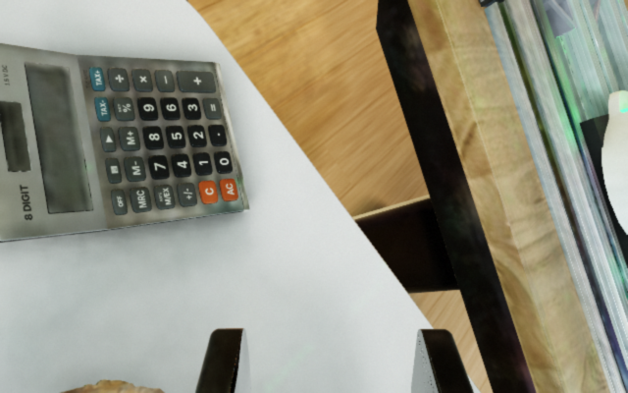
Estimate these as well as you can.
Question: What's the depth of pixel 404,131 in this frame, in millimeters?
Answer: 1503 millimeters from the camera.

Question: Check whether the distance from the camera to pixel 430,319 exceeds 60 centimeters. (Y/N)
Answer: Y

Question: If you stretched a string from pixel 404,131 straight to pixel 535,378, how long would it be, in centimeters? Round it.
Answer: That's roughly 109 centimeters.

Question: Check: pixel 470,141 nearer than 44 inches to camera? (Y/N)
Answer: Y

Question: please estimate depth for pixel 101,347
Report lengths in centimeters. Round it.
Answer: Estimated at 28 centimeters.

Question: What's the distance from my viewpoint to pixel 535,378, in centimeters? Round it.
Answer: Close to 48 centimeters.

